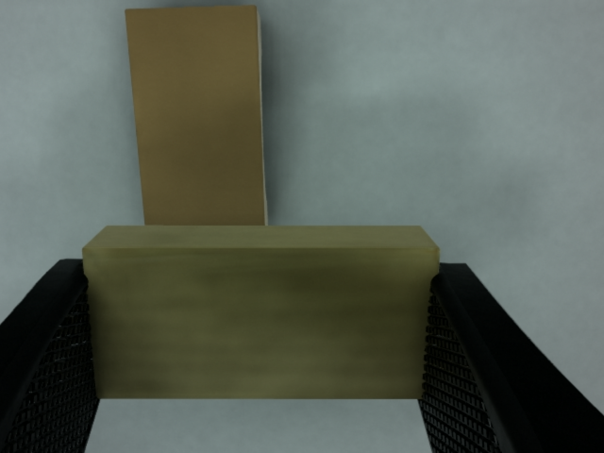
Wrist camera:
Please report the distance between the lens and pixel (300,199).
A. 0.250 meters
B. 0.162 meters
B. 0.162 meters
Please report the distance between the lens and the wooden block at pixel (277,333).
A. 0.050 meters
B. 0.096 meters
B. 0.096 meters
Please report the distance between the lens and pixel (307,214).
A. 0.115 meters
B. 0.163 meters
B. 0.163 meters
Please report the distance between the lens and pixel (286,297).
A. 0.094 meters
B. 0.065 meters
A. 0.094 meters
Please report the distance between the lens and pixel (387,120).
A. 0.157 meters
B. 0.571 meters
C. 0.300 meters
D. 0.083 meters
A. 0.157 meters
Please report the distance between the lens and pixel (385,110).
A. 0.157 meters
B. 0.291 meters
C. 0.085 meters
A. 0.157 meters
